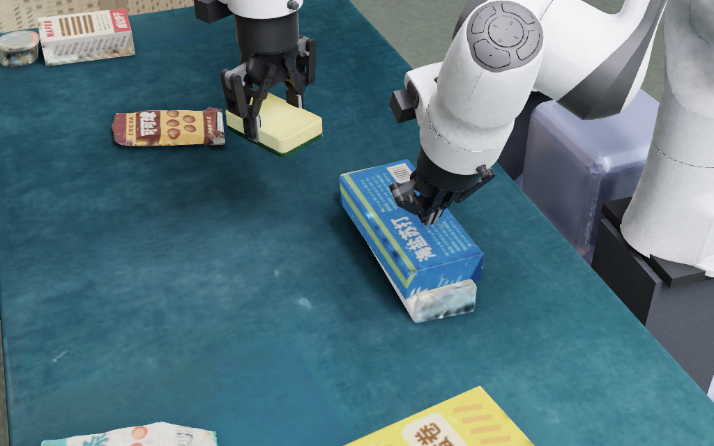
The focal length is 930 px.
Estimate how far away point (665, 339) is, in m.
1.25
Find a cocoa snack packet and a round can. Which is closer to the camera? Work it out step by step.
Cocoa snack packet: pixel (151, 132), depth: about 141.7 cm
Round can: pixel (33, 52), depth: about 163.7 cm
Compare the depths: 141.7 < 163.7
Closer: cocoa snack packet
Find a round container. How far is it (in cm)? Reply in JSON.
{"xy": [20, 39], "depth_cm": 164.1}
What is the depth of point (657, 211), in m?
1.17
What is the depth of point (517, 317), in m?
1.12
